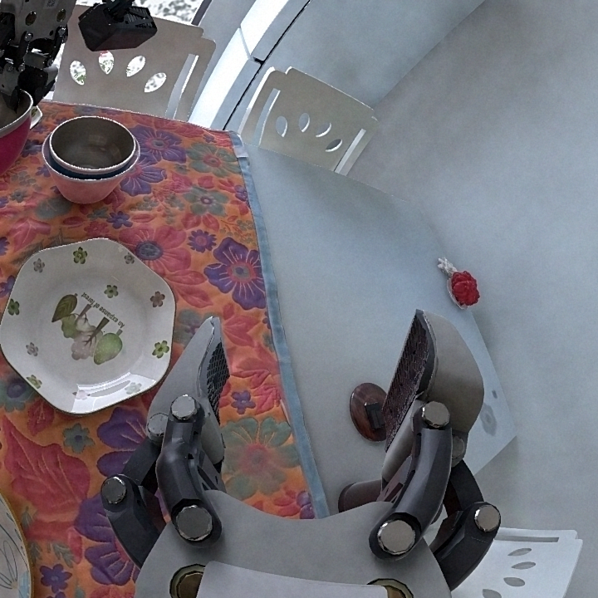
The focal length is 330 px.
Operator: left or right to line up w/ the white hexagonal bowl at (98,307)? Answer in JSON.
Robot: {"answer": "left"}
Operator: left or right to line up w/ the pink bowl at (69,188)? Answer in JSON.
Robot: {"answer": "left"}
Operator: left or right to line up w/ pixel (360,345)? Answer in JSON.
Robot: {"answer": "right"}
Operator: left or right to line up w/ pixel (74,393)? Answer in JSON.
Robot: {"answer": "left"}
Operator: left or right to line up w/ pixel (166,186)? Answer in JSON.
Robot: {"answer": "left"}
